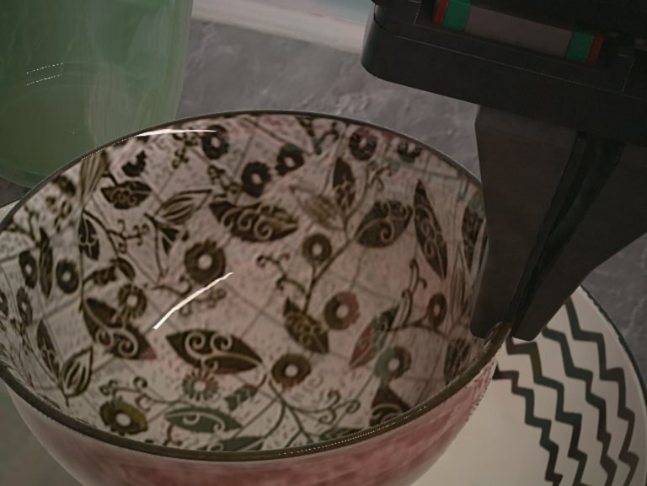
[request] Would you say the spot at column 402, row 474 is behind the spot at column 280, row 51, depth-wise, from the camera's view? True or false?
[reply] false
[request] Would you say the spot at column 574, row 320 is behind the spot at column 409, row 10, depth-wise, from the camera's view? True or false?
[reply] true
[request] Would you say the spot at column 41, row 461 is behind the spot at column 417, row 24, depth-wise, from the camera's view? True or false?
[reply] true
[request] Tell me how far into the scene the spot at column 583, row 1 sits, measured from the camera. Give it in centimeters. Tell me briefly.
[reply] 45.9 cm or so.
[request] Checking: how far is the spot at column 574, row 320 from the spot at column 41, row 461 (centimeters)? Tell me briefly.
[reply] Looks like 14.0 cm.
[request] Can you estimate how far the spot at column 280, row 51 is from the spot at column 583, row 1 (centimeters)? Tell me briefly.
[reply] Just about 36.4 cm.
